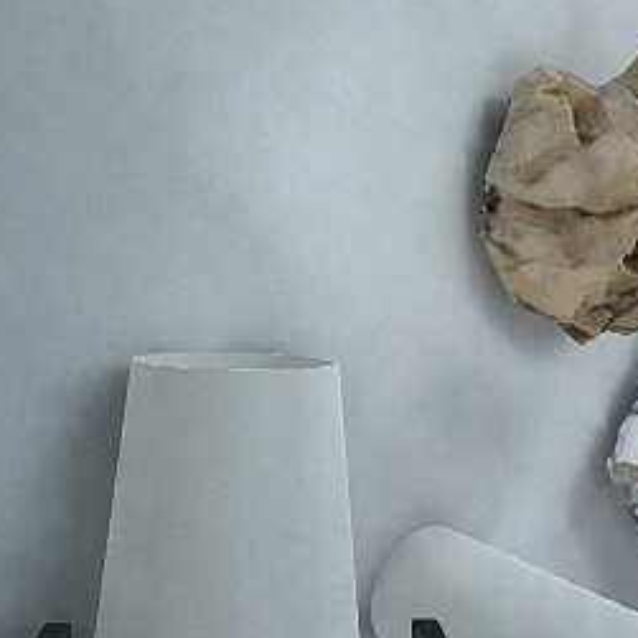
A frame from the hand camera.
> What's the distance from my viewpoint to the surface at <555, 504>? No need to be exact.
The surface at <555, 504> has a depth from the camera of 30 centimeters.
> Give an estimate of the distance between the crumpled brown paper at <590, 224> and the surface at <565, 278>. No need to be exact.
The 3D distance between the crumpled brown paper at <590, 224> and the surface at <565, 278> comes to 2 centimeters.
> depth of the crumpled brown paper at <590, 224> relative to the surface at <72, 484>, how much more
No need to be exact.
Taking the surface at <72, 484> as the reference, the crumpled brown paper at <590, 224> is farther away by 5 centimeters.
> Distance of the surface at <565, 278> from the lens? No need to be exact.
The surface at <565, 278> has a depth from the camera of 23 centimeters.
